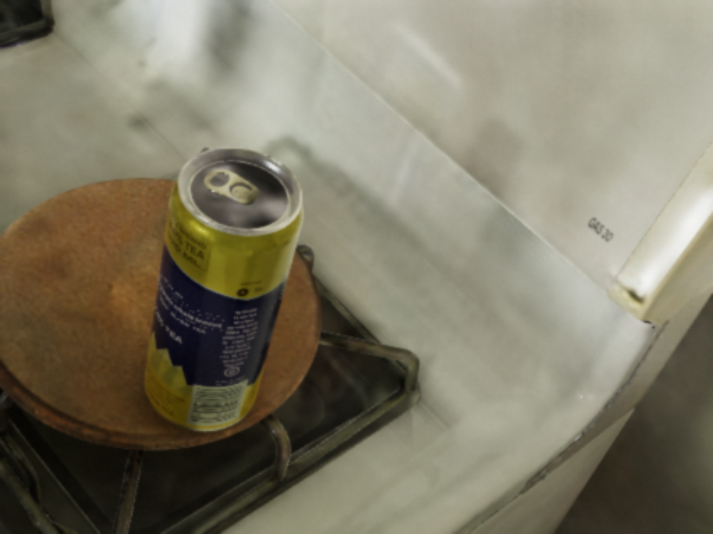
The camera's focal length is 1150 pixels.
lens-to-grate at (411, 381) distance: 666 millimetres
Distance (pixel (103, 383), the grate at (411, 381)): 181 millimetres
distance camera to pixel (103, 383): 580 millimetres
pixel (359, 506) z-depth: 617 millimetres
